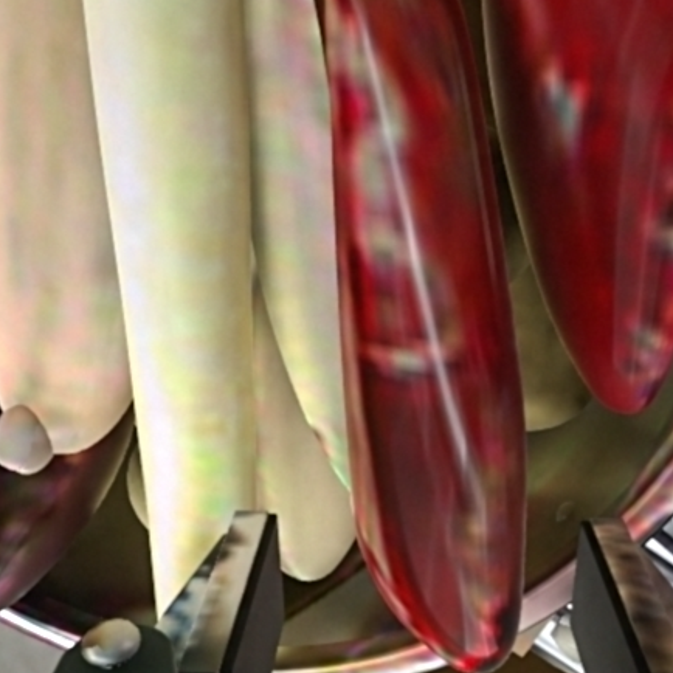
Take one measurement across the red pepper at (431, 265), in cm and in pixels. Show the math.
Physical size: about 2.7 cm
Edge pixels: (336, 275), (505, 259)
Apparent size = sqrt((505 - 336)^2 + (275 - 259)^2) = 170 px
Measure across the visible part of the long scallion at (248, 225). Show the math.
Physical size: about 3.2 cm
Edge pixels: (114, 242), (333, 215)
Apparent size = sqrt((333 - 114)^2 + (242 - 215)^2) = 221 px
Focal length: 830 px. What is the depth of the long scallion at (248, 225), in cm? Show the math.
Distance = focal length * physical size / apparent size = 830 * 3.2 / 221 = 12.0 cm
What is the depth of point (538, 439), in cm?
25.3
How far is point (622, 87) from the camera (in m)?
0.11
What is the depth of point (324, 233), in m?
0.13
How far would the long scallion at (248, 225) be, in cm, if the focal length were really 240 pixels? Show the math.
Distance = focal length * physical size / apparent size = 240 * 3.2 / 221 = 3.5 cm
